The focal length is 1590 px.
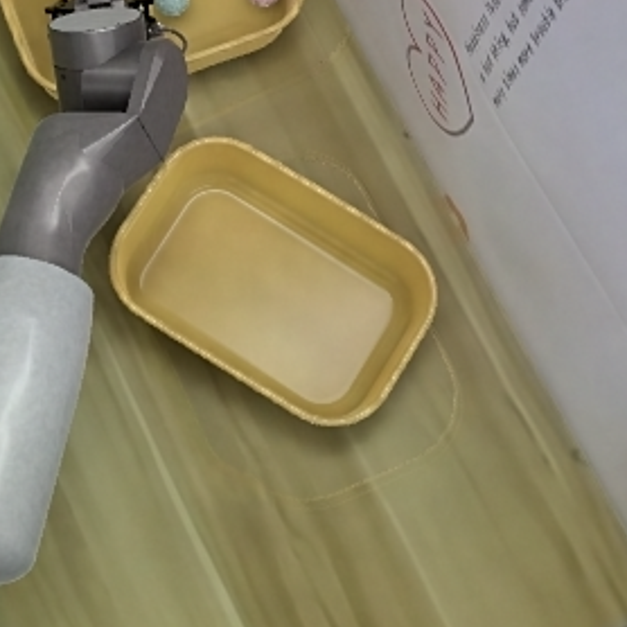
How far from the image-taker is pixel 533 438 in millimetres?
1324

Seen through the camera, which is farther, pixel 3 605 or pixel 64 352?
pixel 3 605

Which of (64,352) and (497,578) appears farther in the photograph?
(497,578)

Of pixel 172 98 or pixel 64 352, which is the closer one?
pixel 64 352

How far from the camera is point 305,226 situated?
4.388ft

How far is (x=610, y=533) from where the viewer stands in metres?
1.313

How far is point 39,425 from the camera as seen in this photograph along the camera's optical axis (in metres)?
0.942

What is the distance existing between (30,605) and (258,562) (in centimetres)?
18.3

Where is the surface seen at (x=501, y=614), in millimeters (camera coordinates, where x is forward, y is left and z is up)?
(1290, -148, -237)

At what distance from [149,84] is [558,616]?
1.816 feet

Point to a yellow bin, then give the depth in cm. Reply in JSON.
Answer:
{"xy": [244, 224], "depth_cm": 133.7}

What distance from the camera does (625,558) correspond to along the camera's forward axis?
1.310 m

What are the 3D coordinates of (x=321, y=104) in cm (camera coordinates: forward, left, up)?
(137.1, -0.7, 18.0)

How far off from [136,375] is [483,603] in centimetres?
33.1

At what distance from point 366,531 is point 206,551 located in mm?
129

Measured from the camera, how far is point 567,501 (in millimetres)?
1315

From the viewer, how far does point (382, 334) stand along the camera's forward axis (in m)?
1.328

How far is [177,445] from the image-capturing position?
129.3cm
